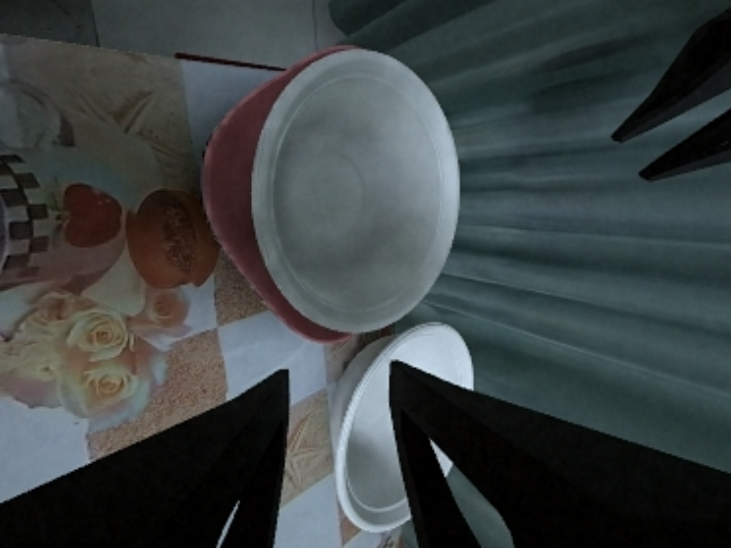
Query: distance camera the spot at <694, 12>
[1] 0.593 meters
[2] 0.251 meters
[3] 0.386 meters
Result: [3] 0.386 meters
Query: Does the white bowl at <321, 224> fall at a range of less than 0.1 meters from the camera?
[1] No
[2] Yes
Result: [1] No
